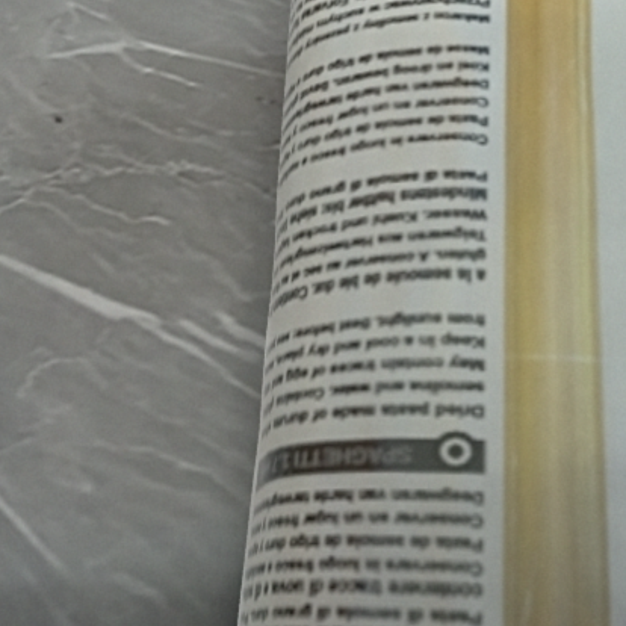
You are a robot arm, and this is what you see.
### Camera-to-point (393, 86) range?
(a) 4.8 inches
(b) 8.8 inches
(a) 4.8 inches

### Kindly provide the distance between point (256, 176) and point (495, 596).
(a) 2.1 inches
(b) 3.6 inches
(b) 3.6 inches

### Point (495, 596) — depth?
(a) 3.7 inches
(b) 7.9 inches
(a) 3.7 inches

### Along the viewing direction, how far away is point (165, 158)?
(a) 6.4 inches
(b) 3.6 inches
(a) 6.4 inches

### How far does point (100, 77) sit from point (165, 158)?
0.9 inches

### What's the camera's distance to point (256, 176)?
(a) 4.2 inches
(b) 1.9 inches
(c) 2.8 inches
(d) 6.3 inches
(d) 6.3 inches

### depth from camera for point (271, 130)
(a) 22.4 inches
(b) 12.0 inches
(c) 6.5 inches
(c) 6.5 inches

